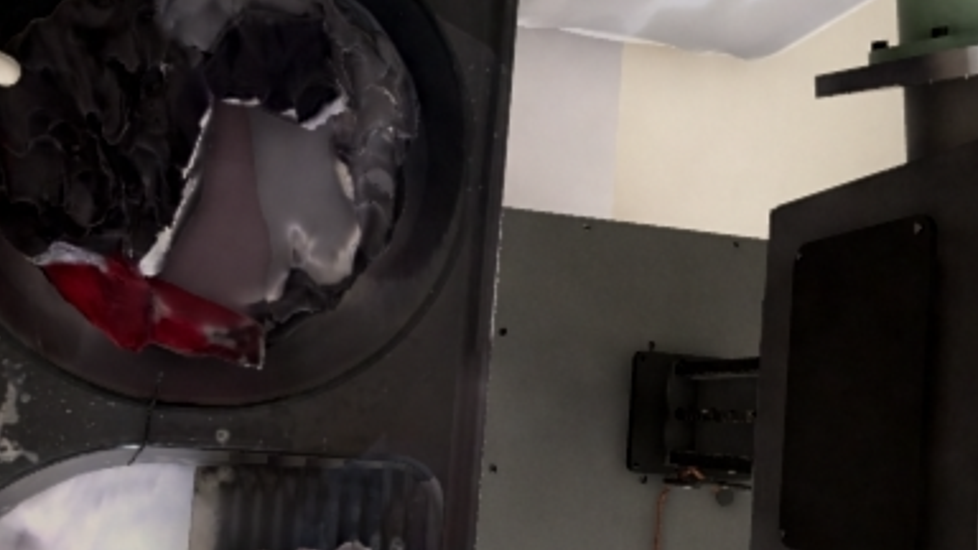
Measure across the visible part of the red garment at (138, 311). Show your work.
Physical span ≈ 21.7 cm
Endpoints: (38, 268), (262, 365)
Span in pixels = √((262 - 38)² + (365 - 268)²) = 244 px
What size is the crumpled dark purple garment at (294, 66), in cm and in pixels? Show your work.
Physical span ≈ 13.2 cm
Endpoints: (218, 43), (351, 84)
Span in pixels = √((351 - 218)² + (84 - 43)²) = 139 px
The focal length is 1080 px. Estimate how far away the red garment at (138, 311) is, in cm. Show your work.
Depth = focal length · physical span / span in pixels = 1080 · 21.7 / 244 = 96.0 cm
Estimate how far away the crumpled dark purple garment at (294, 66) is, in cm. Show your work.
Depth = focal length · physical span / span in pixels = 1080 · 13.2 / 139 = 102.6 cm
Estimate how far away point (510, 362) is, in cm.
146.6
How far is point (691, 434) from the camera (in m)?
1.46
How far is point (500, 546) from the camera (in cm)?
145.3
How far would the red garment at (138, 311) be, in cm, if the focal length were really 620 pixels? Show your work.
Depth = focal length · physical span / span in pixels = 620 · 21.7 / 244 = 55.1 cm
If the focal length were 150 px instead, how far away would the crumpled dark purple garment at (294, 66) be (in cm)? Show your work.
Depth = focal length · physical span / span in pixels = 150 · 13.2 / 139 = 14.2 cm
